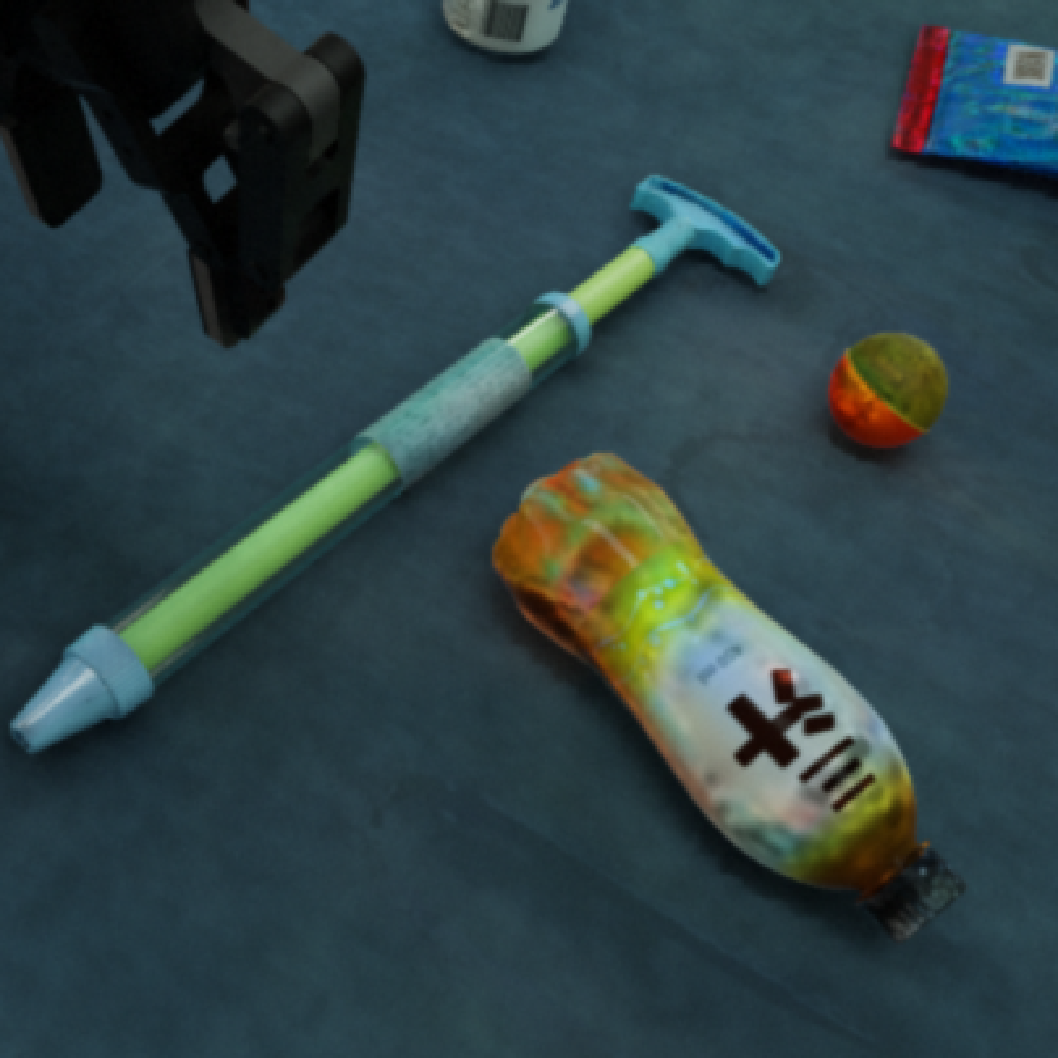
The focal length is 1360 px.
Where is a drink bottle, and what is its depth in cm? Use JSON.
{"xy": [802, 742], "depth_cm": 43.9}
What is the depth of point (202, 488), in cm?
53.9
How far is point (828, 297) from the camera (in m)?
0.65
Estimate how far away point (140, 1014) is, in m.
0.42
